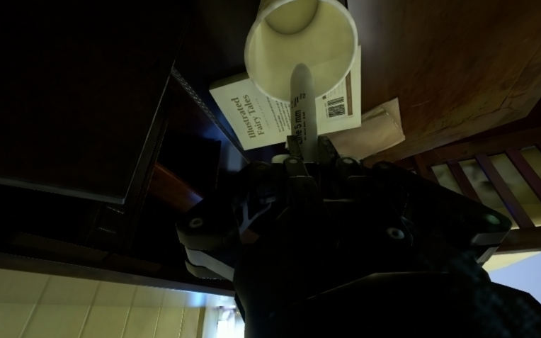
- the spot at column 456, row 20 distance from viewpoint: 27.9cm.
- the grey marker at column 307, row 117 camera range: 16.8cm.
- the spot at column 15, row 49 camera distance: 12.6cm.
- the spot at column 31, row 42 depth (from camera): 13.3cm.
- the spot at column 295, row 307 distance to camera: 4.7cm.
- camera-to-spot at column 471, row 237 distance: 8.5cm.
- the spot at column 48, row 297 depth estimate: 25.7cm.
